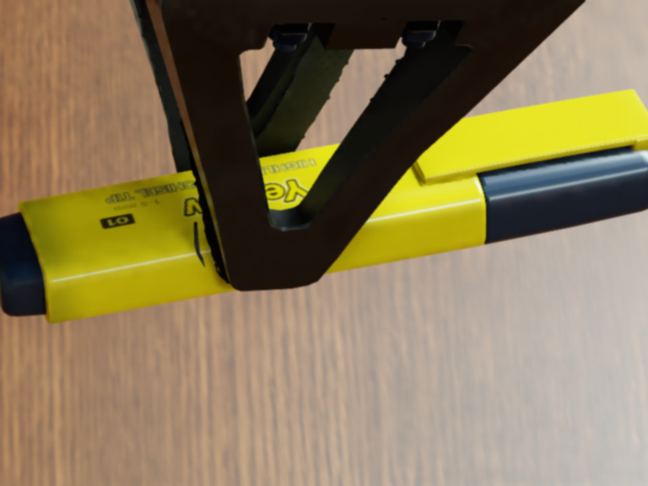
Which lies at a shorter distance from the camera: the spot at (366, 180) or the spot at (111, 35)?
spot at (366, 180)
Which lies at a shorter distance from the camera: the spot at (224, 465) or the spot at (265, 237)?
spot at (265, 237)
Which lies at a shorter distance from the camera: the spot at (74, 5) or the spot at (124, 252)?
spot at (124, 252)
